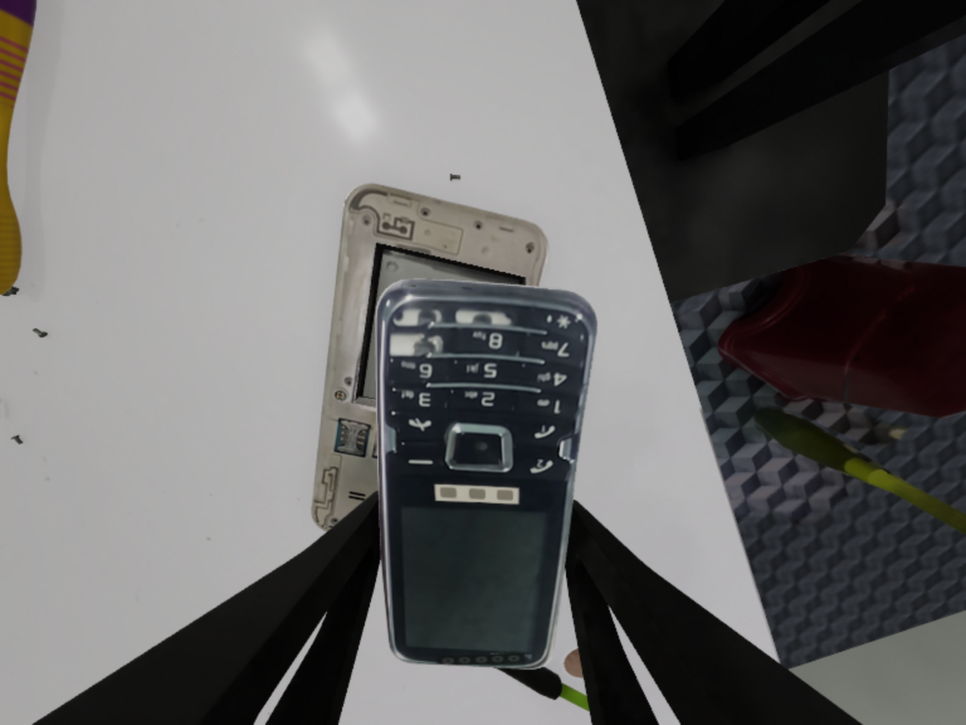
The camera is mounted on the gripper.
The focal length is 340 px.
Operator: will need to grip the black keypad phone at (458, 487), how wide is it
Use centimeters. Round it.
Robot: 5cm.
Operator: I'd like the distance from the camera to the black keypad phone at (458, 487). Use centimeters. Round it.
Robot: 9cm.
